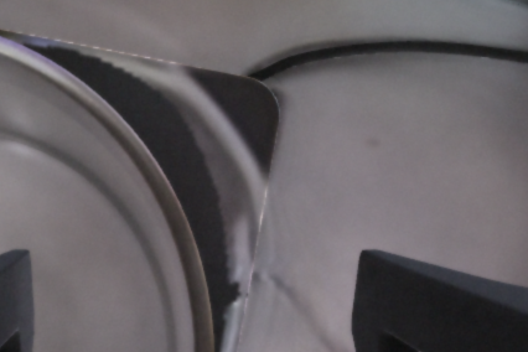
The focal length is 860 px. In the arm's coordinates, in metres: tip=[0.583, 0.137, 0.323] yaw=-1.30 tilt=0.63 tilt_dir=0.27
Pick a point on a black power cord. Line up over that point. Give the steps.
Black power cord: pixel (485, 51)
Where the gripper would land: (159, 343)
Gap right in the picture ≈ 0.196 m
Gap up in the picture ≈ 0.177 m
Picture right, in the arm's axes = (cos(yaw), sin(yaw)) = (cos(-1.30), sin(-1.30)) = (0.267, -0.964)
Picture up, in the arm's axes = (-sin(yaw), cos(yaw)) = (0.964, 0.267)
Move = gap right × picture right + gap up × picture up = 0.196 × (0.267, -0.964) + 0.177 × (0.964, 0.267) = (0.223, -0.142) m
Target = tip + move = (0.583, 0.137) + (0.223, -0.142) = (0.806, -0.005) m
Length of the move = √(0.223² + (-0.142)²) = 0.264 m
Lined up already (within 0.02 m)? 0.264 ≥ 0.02, so no
